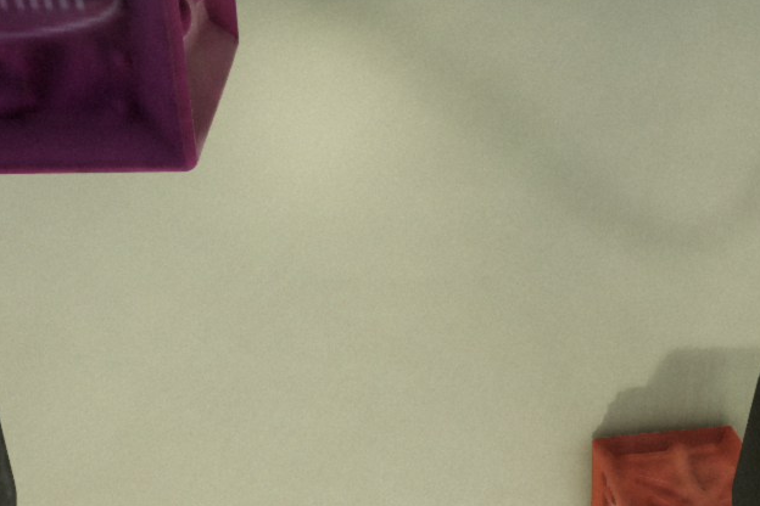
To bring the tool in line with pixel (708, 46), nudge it right.
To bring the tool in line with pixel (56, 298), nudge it left.
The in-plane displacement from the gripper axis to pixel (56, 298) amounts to 0.104 m left and 0.085 m down.
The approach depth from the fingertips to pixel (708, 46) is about 0.182 m.
